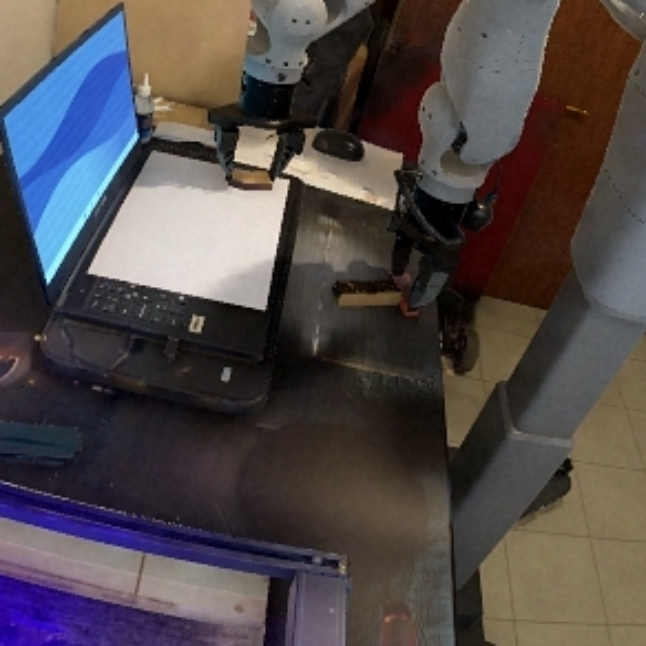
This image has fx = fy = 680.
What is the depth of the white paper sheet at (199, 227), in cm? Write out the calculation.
True size: about 20.8 cm
Edge pixels: (119, 211), (276, 244)
Size in pixels = sqrt((276 - 119)^2 + (244 - 211)^2) = 160 px
Depth = focal length * true size / size in pixels = 680 * 20.8 / 160 = 88.4 cm
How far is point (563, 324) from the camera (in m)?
0.878
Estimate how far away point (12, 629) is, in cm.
44.2
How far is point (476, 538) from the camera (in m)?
1.144
